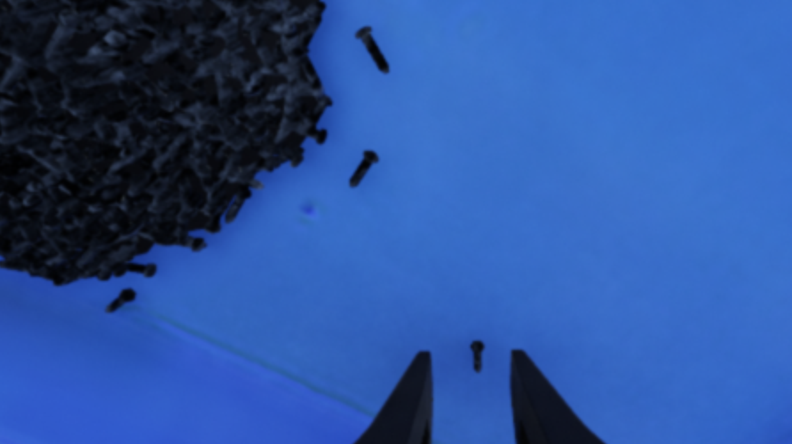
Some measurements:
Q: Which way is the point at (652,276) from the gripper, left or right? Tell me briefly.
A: My answer: right.
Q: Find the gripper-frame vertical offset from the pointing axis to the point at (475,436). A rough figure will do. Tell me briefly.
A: It's 3 centimeters down.
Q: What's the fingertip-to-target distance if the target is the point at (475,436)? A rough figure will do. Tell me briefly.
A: The point at (475,436) is 3 centimeters away.
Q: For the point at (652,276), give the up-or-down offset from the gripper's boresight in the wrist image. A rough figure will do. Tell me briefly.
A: Estimate: 2 centimeters up.
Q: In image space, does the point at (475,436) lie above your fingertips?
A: No.
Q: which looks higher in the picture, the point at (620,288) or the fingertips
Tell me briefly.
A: The point at (620,288) is higher in the picture.
